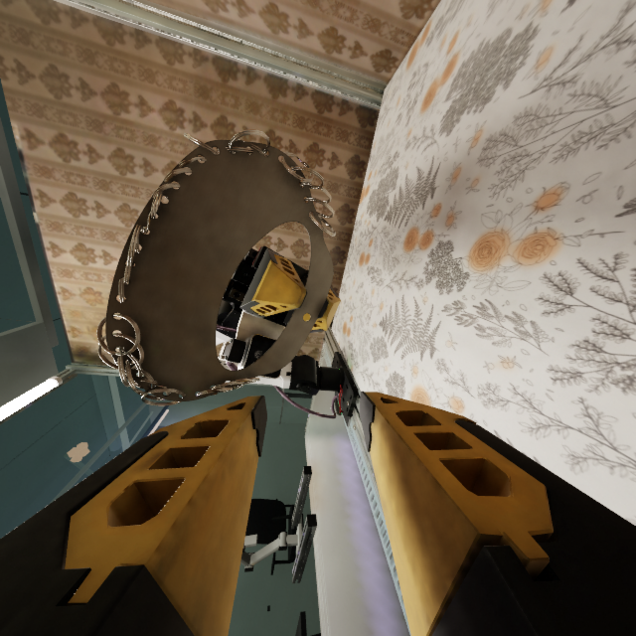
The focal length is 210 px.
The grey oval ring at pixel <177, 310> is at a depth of 4.8 inches.
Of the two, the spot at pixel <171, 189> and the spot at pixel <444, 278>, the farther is the spot at pixel <444, 278>.
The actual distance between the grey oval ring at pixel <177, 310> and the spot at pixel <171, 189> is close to 2.6 inches.
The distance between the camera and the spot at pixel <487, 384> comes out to 7.5 inches.
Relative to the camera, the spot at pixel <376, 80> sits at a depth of 22.5 inches.
